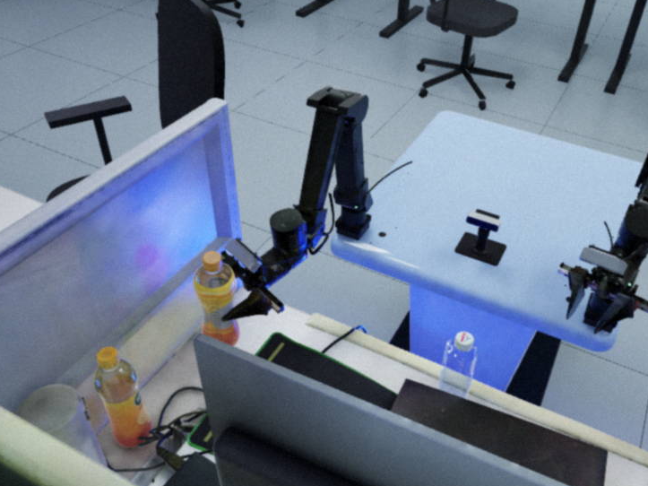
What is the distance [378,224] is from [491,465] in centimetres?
114.0

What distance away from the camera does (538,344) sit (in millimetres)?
2034

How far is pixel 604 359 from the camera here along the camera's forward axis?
2.17 metres

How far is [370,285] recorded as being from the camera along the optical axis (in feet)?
8.11

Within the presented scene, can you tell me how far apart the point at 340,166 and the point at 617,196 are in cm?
83.4

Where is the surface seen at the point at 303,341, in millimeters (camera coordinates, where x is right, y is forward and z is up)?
(-41, 1279, -202)

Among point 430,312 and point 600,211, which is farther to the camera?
point 430,312

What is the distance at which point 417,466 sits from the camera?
1.559 ft

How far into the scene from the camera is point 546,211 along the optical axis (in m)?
1.60

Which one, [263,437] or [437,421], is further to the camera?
[437,421]

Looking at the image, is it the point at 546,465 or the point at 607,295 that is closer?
the point at 546,465

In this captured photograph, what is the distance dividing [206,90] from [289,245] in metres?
0.82

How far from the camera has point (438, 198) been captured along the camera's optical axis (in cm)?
163.6

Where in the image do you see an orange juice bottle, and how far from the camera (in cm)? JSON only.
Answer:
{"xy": [113, 381], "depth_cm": 98.9}

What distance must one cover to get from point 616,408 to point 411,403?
1.30m

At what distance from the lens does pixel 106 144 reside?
7.296 ft

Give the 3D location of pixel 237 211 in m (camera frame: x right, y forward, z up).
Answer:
(-0.174, 1.285, 0.065)

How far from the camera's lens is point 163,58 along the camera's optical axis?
2.04 m

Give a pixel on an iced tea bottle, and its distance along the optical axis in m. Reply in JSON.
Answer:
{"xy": [215, 301], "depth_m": 1.056}
